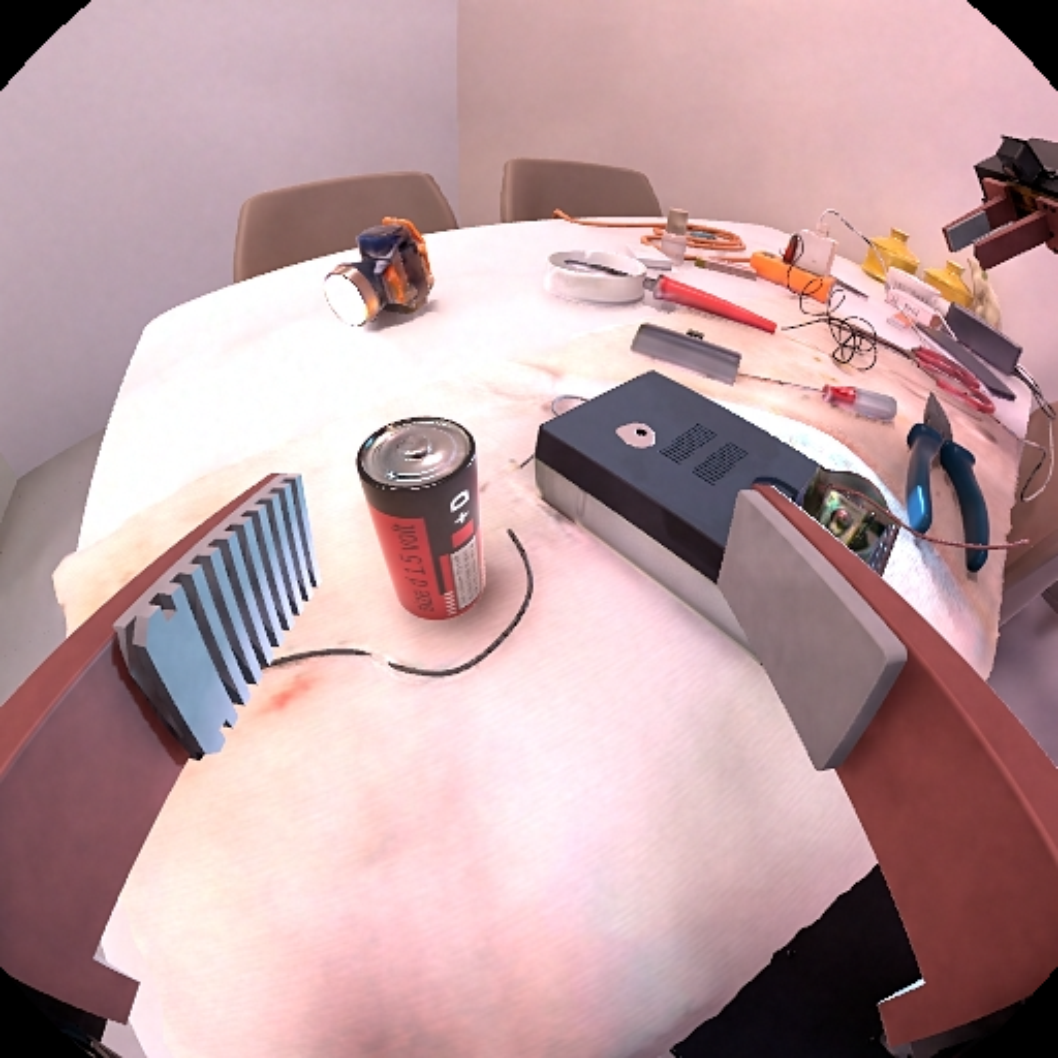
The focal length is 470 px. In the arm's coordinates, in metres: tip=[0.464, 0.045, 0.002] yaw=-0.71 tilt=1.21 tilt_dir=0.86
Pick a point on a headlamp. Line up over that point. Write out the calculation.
Headlamp: at (354, 292)
Going straight down, the gripper lands at: (517, 710)
Error right in the image: about -0.123 m
Error up in the image: about 0.269 m
Image right, in the arm's axes = (cos(yaw), sin(yaw)) = (cos(-0.71), sin(-0.71)) = (0.758, -0.652)
Image up, in the arm's axes = (-sin(yaw), cos(yaw)) = (0.652, 0.758)
Move = error right * image right + error up * image up = -0.123 * (0.758, -0.652) + 0.269 * (0.652, 0.758) = (0.082, 0.284) m
Goal = tip + move = (0.464, 0.045) + (0.082, 0.284) = (0.546, 0.329) m
Distance to move = sqrt(0.082^2 + 0.284^2) = 0.296 m
Lined up before the move (within 0.02 m)? 0.296 >= 0.02, so no
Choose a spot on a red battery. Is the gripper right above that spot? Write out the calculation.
Red battery: at (445, 534)
Going straight down, the gripper lands at: (517, 710)
Error right in the image: about -0.019 m
Error up in the image: about 0.031 m
Image right, in the arm's axes = (cos(yaw), sin(yaw)) = (cos(-0.71), sin(-0.71)) = (0.758, -0.652)
Image up, in the arm's axes = (-sin(yaw), cos(yaw)) = (0.652, 0.758)
Move = error right * image right + error up * image up = -0.019 * (0.758, -0.652) + 0.031 * (0.652, 0.758) = (0.006, 0.036) m
Goal = tip + move = (0.464, 0.045) + (0.006, 0.036) = (0.470, 0.081) m
Distance to move = sqrt(0.006^2 + 0.036^2) = 0.036 m
Lined up (within 0.02 m)? 0.036 >= 0.02, so no
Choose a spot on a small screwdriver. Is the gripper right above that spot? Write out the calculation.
Small screwdriver: at (856, 399)
Going straight down, the gripper lands at: (517, 710)
Error right in the image: about 0.212 m
Error up in the image: about 0.180 m
Image right, in the arm's axes = (cos(yaw), sin(yaw)) = (cos(-0.71), sin(-0.71)) = (0.758, -0.652)
Image up, in the arm's axes = (-sin(yaw), cos(yaw)) = (0.652, 0.758)
Move = error right * image right + error up * image up = 0.212 * (0.758, -0.652) + 0.180 * (0.652, 0.758) = (0.278, -0.002) m
Goal = tip + move = (0.464, 0.045) + (0.278, -0.002) = (0.742, 0.043) m
Distance to move = sqrt(0.278^2 + (-0.002)^2) = 0.278 m
Lined up (within 0.02 m)? 0.278 >= 0.02, so no
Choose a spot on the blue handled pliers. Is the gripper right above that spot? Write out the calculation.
Blue handled pliers: at (918, 472)
Going straight down, the gripper lands at: (517, 710)
Error right in the image: about 0.208 m
Error up in the image: about 0.103 m
Image right, in the arm's axes = (cos(yaw), sin(yaw)) = (cos(-0.71), sin(-0.71)) = (0.758, -0.652)
Image up, in the arm's axes = (-sin(yaw), cos(yaw)) = (0.652, 0.758)
Move = error right * image right + error up * image up = 0.208 * (0.758, -0.652) + 0.103 * (0.652, 0.758) = (0.225, -0.058) m
Goal = tip + move = (0.464, 0.045) + (0.225, -0.058) = (0.689, -0.013) m
Distance to move = sqrt(0.225^2 + (-0.058)^2) = 0.232 m
Lined up (within 0.02 m)? 0.232 >= 0.02, so no
